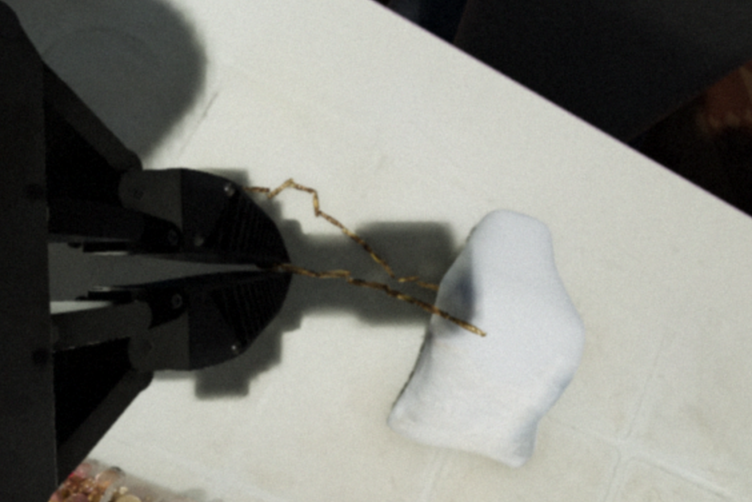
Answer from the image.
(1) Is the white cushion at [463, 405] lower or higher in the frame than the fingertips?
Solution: Lower.
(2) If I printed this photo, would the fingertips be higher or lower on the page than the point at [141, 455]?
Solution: Higher.
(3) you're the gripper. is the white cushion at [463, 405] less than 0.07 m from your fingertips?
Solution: No.
